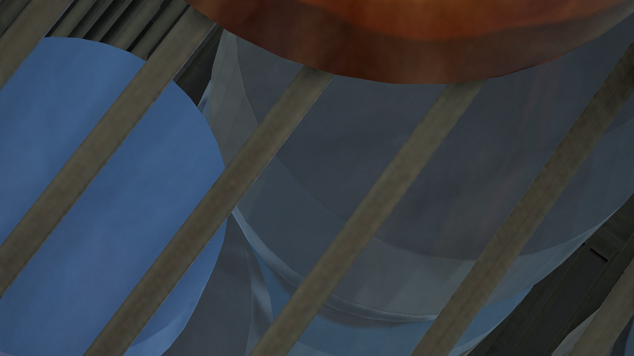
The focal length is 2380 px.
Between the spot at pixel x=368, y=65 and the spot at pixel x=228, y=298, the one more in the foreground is the spot at pixel x=368, y=65.
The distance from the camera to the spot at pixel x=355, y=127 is 10.5 inches.
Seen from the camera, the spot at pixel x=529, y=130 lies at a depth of 10.1 inches.
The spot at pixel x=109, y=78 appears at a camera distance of 8.4 inches.
